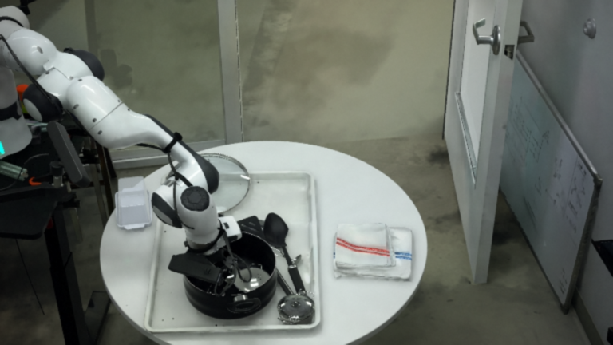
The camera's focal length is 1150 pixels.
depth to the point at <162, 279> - 3.07 meters
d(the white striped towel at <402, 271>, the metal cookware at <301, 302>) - 0.31 meters
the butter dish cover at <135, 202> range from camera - 3.20 meters
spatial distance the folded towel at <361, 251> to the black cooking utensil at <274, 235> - 0.26 meters
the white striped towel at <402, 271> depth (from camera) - 3.06 meters
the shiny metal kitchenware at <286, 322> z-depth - 2.89 meters
